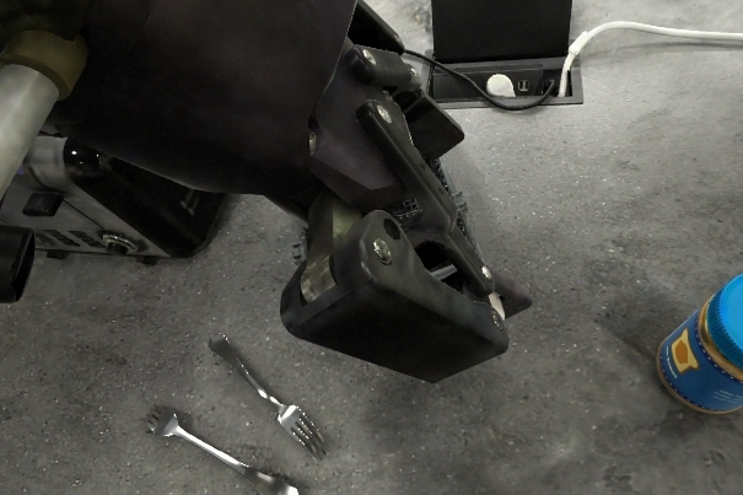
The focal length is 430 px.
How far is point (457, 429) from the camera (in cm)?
38.9
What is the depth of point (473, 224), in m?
0.50
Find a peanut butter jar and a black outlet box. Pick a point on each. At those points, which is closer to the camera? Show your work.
Peanut butter jar: pixel (687, 351), depth: about 32.6 cm
Black outlet box: pixel (494, 17), depth: about 62.4 cm
Comparison: 32.6 < 62.4
Closer: peanut butter jar
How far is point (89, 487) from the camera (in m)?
0.42
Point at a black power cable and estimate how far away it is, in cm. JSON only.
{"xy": [547, 86], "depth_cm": 60.6}
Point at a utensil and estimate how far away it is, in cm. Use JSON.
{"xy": [217, 339], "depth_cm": 47.1}
